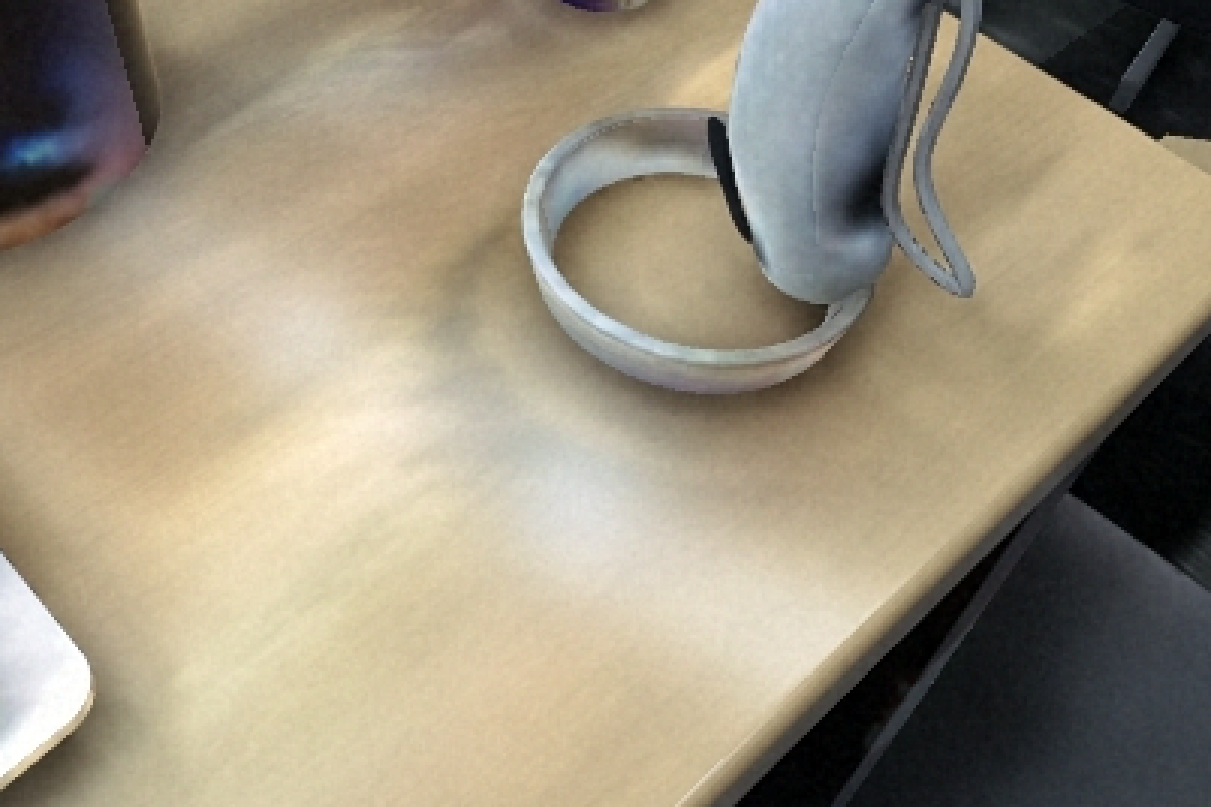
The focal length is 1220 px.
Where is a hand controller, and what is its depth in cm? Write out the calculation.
Position in the image: (857, 34)
Edges: (609, 364), (981, 19)
Span in the image = sqrt((981 - 609)**2 + (364 - 19)**2) = 507 px
Real span ~ 12.6 cm
Depth = focal length * real span / span in the image = 1220 * 12.6 / 507 = 30.3 cm
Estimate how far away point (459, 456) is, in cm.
31.3
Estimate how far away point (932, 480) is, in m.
0.316
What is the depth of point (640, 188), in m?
0.382
